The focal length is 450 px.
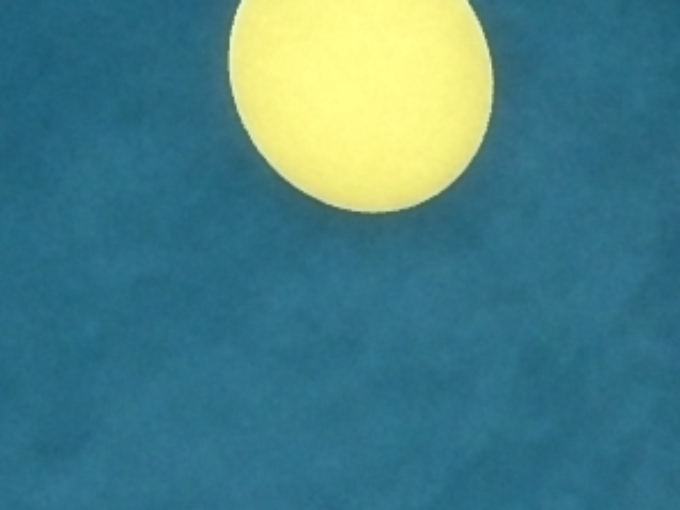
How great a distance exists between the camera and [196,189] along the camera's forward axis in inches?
4.74

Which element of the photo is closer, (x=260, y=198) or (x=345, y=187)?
(x=345, y=187)

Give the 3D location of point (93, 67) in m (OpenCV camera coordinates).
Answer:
(-0.048, -0.041, 0.126)

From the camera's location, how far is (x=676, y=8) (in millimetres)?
109

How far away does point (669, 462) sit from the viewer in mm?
98

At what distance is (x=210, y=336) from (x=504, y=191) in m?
0.08

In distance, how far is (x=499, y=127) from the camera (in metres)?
0.11

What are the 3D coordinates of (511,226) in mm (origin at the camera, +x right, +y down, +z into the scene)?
(46, -7, 110)

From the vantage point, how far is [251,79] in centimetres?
8.0

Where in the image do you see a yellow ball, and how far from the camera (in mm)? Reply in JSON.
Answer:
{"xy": [345, 47], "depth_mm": 70}

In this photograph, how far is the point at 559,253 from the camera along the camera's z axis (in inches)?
4.23

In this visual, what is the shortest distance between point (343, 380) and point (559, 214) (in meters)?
0.07

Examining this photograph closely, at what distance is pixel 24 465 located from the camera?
0.12 meters

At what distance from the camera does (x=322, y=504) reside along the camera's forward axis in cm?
11.0

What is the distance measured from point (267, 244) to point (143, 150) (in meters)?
0.03

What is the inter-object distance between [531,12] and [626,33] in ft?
0.09
